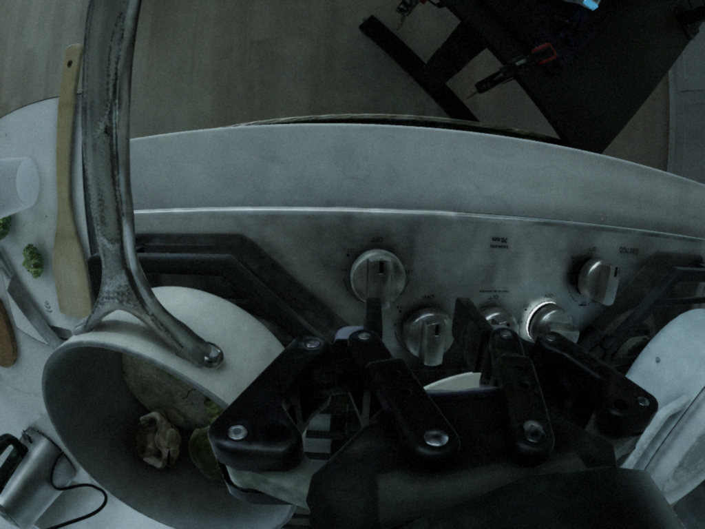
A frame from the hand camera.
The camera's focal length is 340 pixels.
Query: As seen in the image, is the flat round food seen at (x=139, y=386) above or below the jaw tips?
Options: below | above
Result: below
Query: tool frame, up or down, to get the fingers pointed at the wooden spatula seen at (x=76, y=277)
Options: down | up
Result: down
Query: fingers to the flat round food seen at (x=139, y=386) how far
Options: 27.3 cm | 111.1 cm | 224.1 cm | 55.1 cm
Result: 27.3 cm
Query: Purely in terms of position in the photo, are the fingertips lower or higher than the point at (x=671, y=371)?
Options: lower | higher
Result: higher
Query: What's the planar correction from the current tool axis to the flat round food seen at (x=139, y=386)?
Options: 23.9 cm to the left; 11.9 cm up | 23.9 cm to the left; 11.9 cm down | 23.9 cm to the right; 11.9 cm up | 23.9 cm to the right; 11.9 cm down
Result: 23.9 cm to the left; 11.9 cm down
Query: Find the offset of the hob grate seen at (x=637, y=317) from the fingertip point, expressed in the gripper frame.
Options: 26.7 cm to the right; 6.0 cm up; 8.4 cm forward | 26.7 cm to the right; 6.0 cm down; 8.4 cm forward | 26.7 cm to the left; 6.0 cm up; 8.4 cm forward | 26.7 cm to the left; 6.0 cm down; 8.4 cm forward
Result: 26.7 cm to the right; 6.0 cm down; 8.4 cm forward
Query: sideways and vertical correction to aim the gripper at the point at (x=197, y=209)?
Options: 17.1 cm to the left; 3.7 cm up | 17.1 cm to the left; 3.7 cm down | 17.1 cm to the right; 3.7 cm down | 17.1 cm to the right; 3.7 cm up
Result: 17.1 cm to the left; 3.7 cm up
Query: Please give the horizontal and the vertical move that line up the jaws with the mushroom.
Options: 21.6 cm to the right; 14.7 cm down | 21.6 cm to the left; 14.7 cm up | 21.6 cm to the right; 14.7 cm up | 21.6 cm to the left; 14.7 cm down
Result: 21.6 cm to the left; 14.7 cm down
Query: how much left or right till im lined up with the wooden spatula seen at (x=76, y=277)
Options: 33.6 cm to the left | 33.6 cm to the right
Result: 33.6 cm to the left
